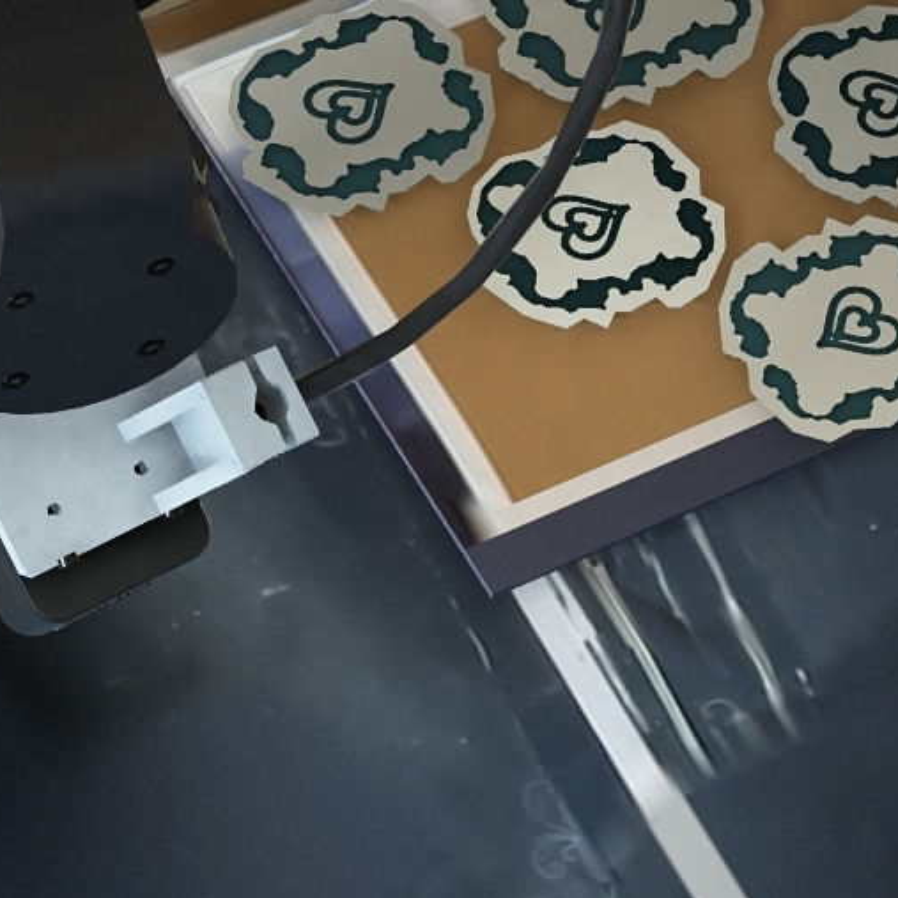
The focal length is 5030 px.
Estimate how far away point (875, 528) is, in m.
1.114
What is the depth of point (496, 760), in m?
1.085
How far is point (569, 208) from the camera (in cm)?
115.0
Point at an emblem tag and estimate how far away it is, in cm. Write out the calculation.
Location: (401, 124)
Edges: (244, 141), (490, 76)
Size in pixels = √((490 − 244)² + (141 − 76)²) = 254 px
True size ≈ 6.1 cm
Distance from the camera = focal length × true size / size in pixels = 5030 × 6.1 / 254 = 120.8 cm
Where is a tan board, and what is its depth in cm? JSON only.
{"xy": [688, 422], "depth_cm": 112.4}
